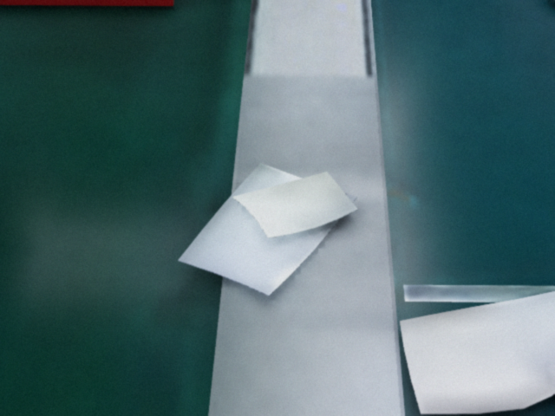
The camera is separated from the white paper scrap at pixel (x=223, y=253) by 26.2 cm.
From the point at (x=540, y=133) to the white paper scrap at pixel (x=223, y=253) it is 10.8 cm.
Seen from the camera, the point at (x=540, y=133) lies at a depth of 30.6 cm.
The 3D distance between the point at (x=474, y=334) and the point at (x=27, y=392) comes to 10.6 cm.
Taking depth into account, the point at (x=423, y=245) and the point at (x=52, y=413) are 10.3 cm apart.
Between the point at (x=276, y=381) and the point at (x=423, y=245), the one that comes first in depth is the point at (x=276, y=381).
Taking depth into account, the point at (x=276, y=381) and the point at (x=208, y=177) are 8.9 cm apart.
